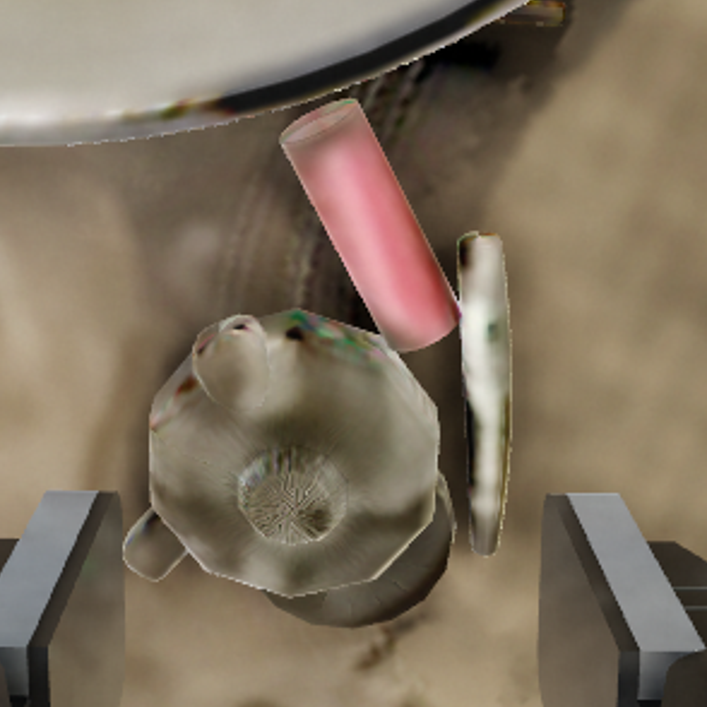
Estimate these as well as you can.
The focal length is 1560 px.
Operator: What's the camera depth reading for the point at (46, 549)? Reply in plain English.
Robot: It's roughly 136 mm from the lens.
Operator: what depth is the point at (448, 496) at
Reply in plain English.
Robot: Estimated at 186 mm.
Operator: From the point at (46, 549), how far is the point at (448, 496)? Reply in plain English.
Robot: About 63 mm apart.
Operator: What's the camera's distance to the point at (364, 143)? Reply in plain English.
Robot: About 162 mm from the camera.
